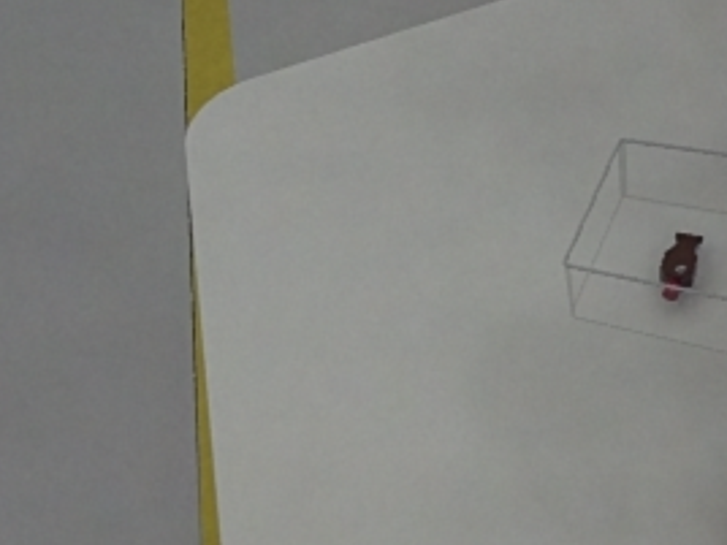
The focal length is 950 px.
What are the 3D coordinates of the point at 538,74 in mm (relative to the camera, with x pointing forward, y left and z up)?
(619, -110, 125)

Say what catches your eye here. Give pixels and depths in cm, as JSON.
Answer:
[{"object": "clear box", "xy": [657, 180], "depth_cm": 51.3}]

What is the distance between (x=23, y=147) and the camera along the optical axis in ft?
6.045

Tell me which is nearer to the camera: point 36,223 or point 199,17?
point 36,223

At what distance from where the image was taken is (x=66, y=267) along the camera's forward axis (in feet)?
5.248

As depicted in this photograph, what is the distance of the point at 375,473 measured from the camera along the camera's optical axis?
0.458 meters

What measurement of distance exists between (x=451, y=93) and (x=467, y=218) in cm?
11.2

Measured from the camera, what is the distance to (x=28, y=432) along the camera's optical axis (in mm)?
1387

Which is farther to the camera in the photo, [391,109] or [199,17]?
[199,17]

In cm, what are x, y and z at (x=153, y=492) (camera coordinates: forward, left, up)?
(127.5, 28.8, -30.0)

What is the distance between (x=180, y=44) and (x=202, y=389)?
866 mm

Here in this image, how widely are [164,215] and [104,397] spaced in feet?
1.206

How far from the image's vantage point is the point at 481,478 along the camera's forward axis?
44.4cm

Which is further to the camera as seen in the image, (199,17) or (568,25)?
(199,17)

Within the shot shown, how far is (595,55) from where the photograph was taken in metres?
0.618

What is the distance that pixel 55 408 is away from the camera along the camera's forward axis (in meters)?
1.406

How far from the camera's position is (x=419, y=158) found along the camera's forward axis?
59.4 centimetres

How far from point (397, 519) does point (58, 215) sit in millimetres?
1388
